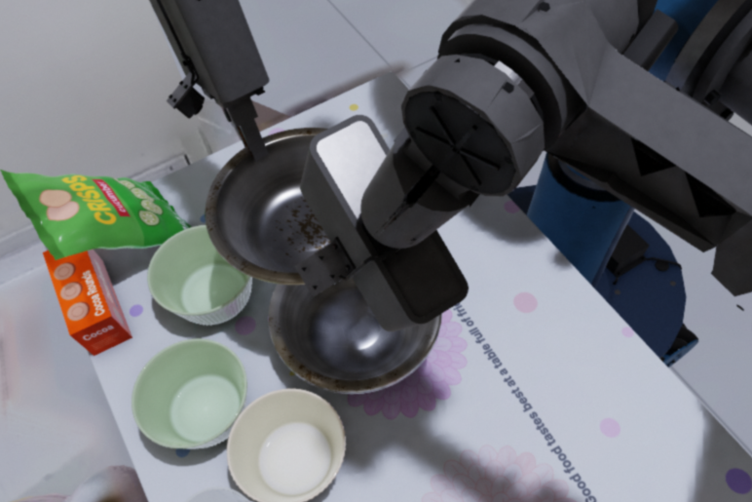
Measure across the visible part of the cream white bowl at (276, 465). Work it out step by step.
True size ~ 11.5 cm
Opposite edges: (226, 447), (345, 447)
Apparent size = 345 - 226 = 119 px
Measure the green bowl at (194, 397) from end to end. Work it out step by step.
True size ~ 11.8 cm
Opposite edges: (132, 393), (247, 393)
Apparent size = 247 - 132 = 115 px
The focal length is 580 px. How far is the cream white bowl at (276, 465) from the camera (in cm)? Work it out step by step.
Distance from the camera = focal length * true size / apparent size = 580 * 11.5 / 119 = 56.1 cm
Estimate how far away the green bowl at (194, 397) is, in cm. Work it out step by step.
Distance from the camera = focal length * true size / apparent size = 580 * 11.8 / 115 = 59.5 cm
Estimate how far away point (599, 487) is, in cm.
58.0
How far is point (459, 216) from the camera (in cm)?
74.1
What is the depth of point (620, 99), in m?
0.215
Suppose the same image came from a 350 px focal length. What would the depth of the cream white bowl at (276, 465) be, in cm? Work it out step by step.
Distance from the camera = focal length * true size / apparent size = 350 * 11.5 / 119 = 33.8 cm
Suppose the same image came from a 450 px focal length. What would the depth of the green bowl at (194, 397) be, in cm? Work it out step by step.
Distance from the camera = focal length * true size / apparent size = 450 * 11.8 / 115 = 46.2 cm
